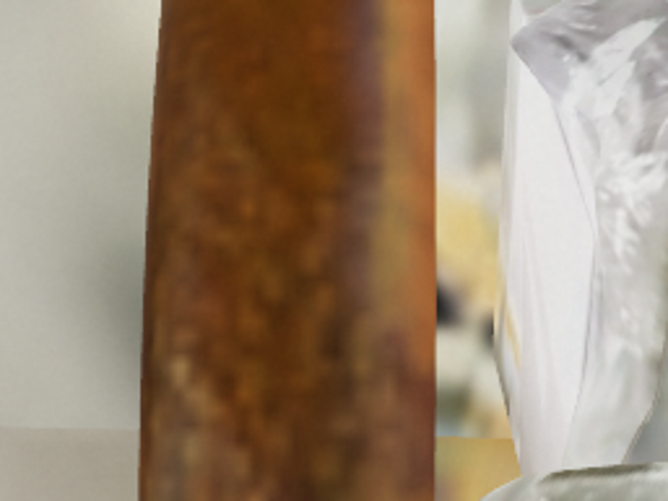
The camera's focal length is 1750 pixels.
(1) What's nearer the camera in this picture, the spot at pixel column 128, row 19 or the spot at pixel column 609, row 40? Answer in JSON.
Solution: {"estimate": "spot at pixel column 609, row 40"}
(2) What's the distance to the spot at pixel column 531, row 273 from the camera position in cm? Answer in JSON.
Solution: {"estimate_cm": 119.0}
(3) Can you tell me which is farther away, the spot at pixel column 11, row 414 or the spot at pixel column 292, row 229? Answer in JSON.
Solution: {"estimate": "spot at pixel column 11, row 414"}
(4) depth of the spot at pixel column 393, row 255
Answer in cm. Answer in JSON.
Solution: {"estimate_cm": 11.7}
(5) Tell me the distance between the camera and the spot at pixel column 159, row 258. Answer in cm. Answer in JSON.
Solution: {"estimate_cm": 11.8}
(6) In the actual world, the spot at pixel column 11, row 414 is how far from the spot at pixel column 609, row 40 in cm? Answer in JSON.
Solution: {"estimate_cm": 71.5}
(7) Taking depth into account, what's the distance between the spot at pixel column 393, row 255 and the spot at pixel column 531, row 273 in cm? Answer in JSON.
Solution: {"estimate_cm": 108.1}
